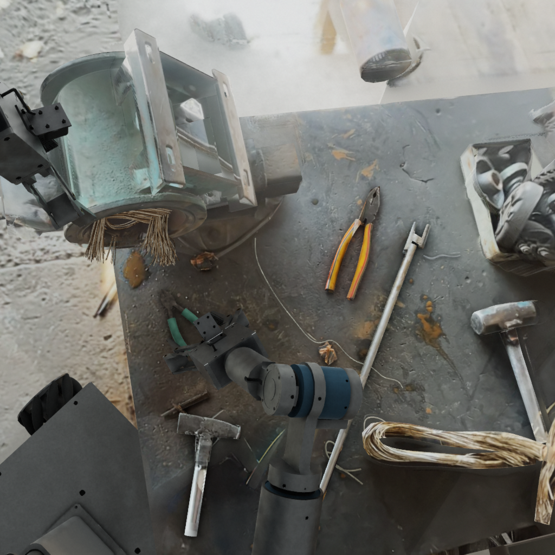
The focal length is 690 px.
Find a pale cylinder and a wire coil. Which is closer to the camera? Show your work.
Pale cylinder: at (381, 63), depth ~ 176.9 cm
Wire coil: at (513, 444), depth ~ 112.2 cm
Compare the depths: 112.2 < 176.9
Answer: wire coil
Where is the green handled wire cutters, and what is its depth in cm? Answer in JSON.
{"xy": [167, 298], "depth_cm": 113.7}
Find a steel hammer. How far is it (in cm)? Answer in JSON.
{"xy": [528, 314], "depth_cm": 120.1}
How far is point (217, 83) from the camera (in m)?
0.964
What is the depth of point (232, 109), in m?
0.981
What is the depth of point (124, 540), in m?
1.606
